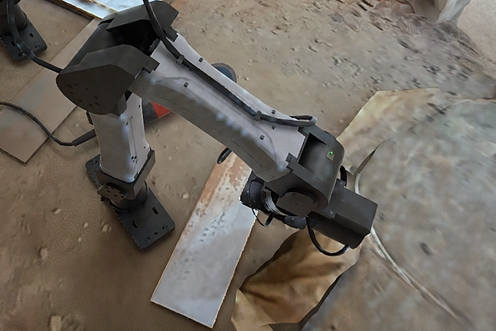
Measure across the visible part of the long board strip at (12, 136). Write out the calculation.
Actual size ≈ 7.8 cm
Endpoints: (1, 149), (30, 117)
Size in the image = √((30 - 1)² + (149 - 117)²) = 43 px
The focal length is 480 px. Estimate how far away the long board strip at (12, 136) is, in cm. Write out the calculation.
Distance = focal length × actual size / size in the image = 480 × 7.8 / 43 = 87.1 cm
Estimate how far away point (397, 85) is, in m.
1.000
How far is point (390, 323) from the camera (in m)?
0.726
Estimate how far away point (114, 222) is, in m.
0.818
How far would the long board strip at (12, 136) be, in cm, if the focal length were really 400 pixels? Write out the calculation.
Distance = focal length × actual size / size in the image = 400 × 7.8 / 43 = 72.6 cm
